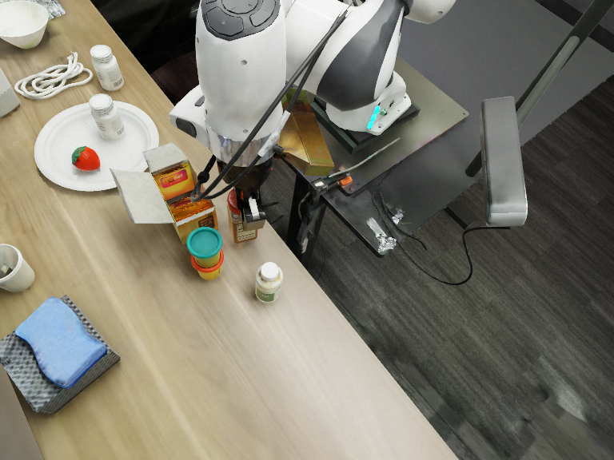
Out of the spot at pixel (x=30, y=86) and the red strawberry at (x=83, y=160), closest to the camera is the red strawberry at (x=83, y=160).
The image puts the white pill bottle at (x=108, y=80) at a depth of 33.0 inches.
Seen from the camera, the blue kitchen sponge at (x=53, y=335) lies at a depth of 21.2 inches.
